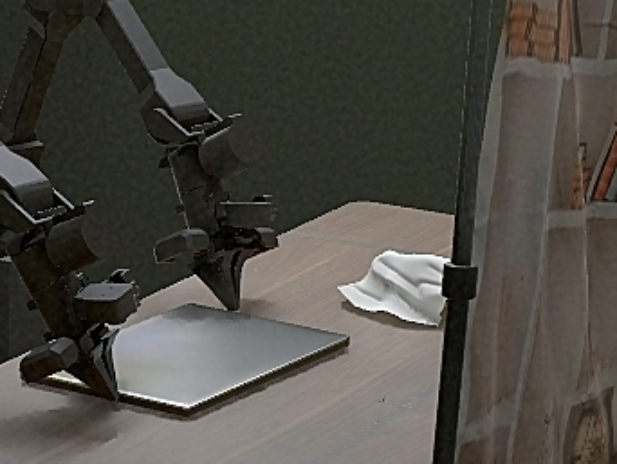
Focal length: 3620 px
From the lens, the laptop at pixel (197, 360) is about 4.27 m away.
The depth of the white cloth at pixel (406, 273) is 4.54 m.
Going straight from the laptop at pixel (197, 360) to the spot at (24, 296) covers 0.57 m.
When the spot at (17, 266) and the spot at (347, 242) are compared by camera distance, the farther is the spot at (347, 242).
